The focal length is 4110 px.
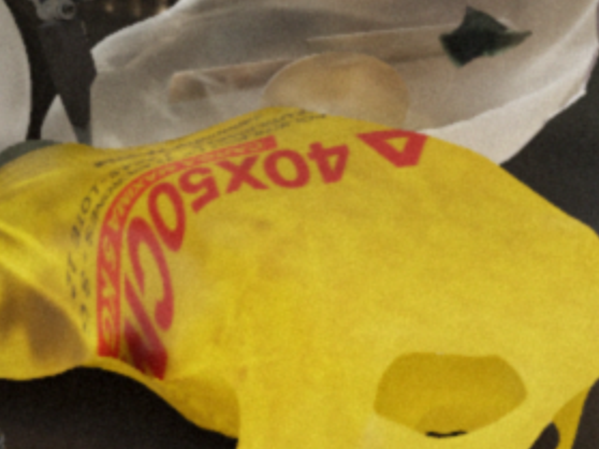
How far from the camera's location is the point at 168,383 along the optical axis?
5.551ft

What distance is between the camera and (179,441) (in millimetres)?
1738

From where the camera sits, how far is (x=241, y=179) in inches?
66.88

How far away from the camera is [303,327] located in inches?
64.00

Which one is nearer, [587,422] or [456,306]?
[456,306]

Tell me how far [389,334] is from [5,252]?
198mm

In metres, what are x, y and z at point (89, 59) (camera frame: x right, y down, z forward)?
(-0.092, -0.073, 1.806)

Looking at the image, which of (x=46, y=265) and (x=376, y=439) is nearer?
(x=376, y=439)

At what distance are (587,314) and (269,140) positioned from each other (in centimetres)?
17.1

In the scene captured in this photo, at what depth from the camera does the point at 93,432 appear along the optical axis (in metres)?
1.740

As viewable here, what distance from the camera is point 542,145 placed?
1.856 m

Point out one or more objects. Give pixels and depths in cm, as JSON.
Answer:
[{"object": "yellow plastic bag", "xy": [280, 237], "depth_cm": 166.6}]

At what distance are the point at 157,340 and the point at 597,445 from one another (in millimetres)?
198

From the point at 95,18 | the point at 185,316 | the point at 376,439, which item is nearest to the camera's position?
the point at 376,439

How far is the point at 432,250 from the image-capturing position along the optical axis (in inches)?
65.79

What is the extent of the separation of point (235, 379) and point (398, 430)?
93mm

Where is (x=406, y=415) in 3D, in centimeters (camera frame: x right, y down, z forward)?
(4.2, 7.4, 160.0)

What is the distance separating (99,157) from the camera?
1749mm
